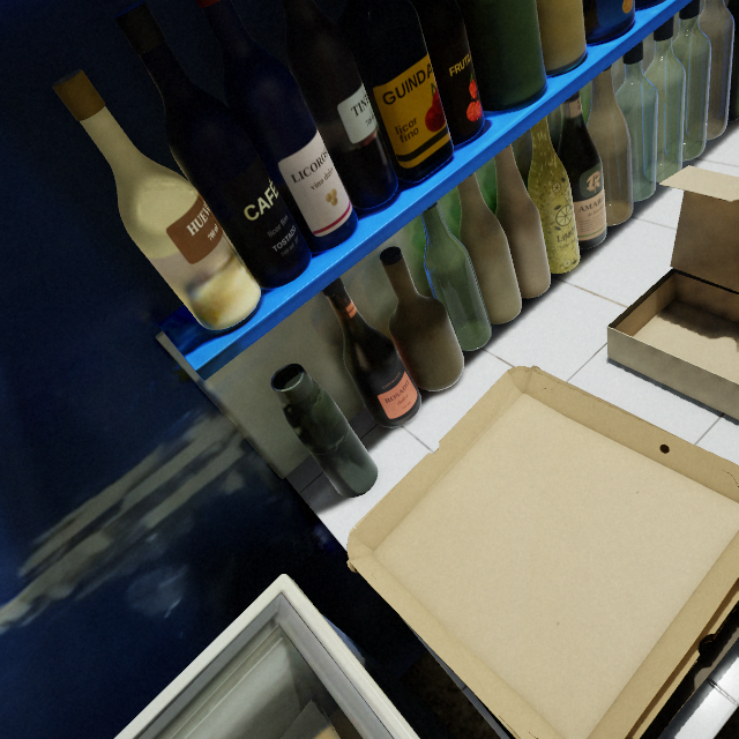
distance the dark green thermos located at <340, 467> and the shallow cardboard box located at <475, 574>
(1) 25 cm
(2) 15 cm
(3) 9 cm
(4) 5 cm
1
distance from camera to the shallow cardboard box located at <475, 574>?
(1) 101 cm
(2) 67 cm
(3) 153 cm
2
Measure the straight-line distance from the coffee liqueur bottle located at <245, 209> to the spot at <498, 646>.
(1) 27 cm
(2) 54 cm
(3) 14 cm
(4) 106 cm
2
